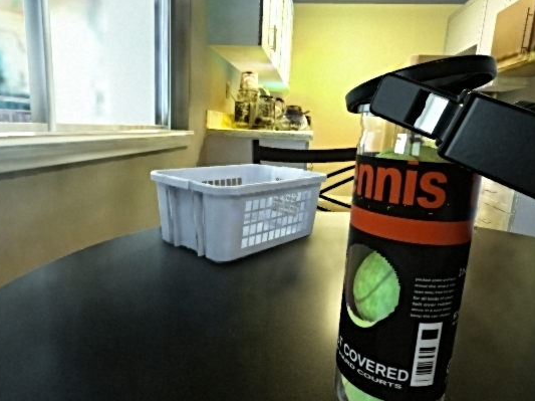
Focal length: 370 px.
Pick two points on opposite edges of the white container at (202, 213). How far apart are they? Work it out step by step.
True size ≈ 27.8 cm
Edges: (160, 218), (316, 208)
Size in pixels = √((316 - 160)² + (218 - 208)²) = 156 px
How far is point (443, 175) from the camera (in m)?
0.192
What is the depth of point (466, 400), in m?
0.290
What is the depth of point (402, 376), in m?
0.217
